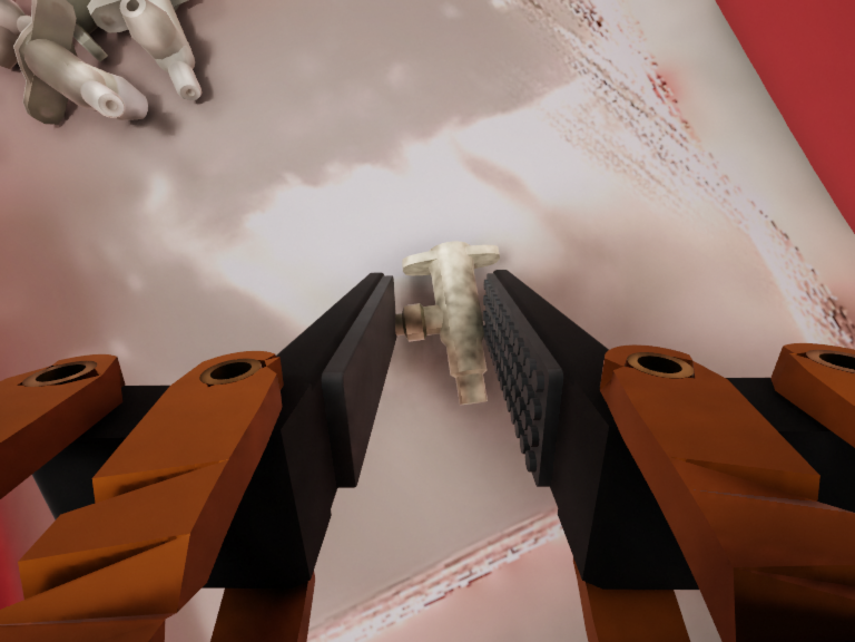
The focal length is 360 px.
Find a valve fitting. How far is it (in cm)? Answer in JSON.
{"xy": [468, 366], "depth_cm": 10.3}
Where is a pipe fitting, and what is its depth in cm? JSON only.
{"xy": [51, 84], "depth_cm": 13.1}
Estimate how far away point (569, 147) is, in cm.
14.3
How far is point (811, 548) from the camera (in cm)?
1.8
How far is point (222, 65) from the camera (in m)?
0.153
